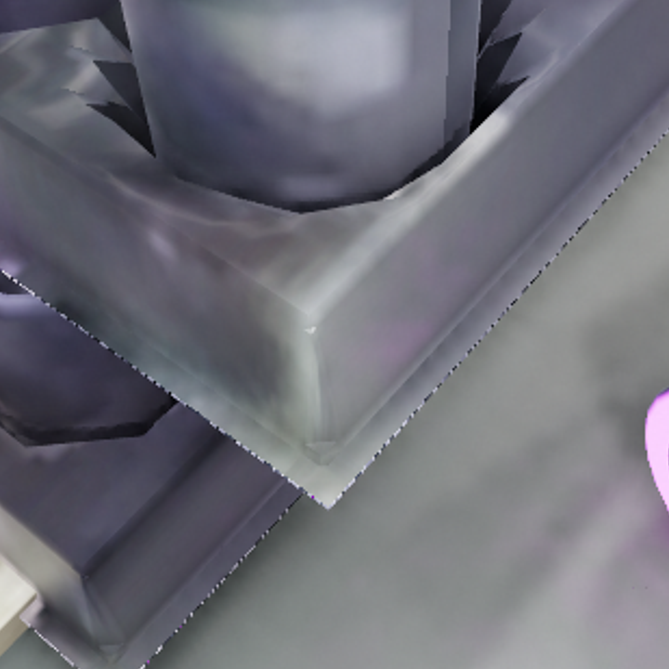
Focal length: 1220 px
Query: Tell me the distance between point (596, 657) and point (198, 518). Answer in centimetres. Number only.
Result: 9.2
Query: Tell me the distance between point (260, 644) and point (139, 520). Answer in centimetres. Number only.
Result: 4.5
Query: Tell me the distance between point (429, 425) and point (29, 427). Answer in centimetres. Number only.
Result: 9.7
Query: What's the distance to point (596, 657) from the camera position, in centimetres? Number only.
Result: 26.8
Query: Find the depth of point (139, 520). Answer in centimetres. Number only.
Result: 24.9
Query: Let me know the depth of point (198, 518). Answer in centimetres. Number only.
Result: 26.6
